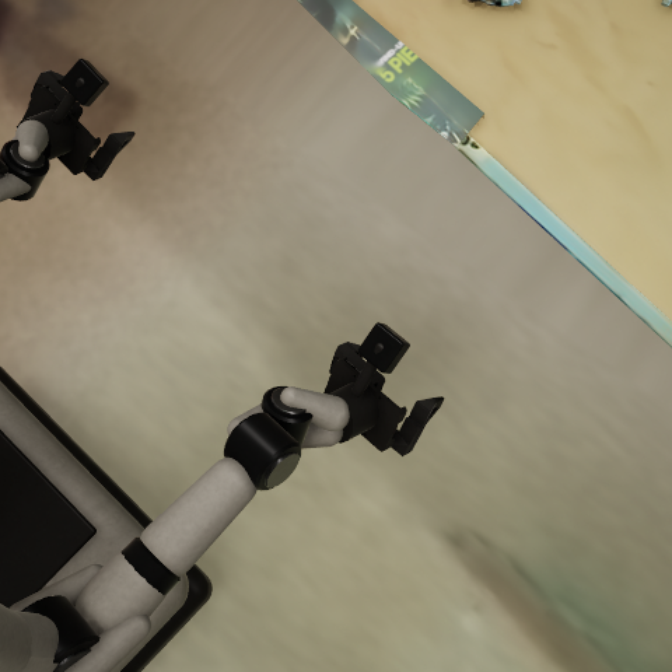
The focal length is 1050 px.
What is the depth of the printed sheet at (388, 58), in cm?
93.3
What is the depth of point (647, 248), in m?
0.83
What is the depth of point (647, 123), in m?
0.86
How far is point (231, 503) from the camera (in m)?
1.06
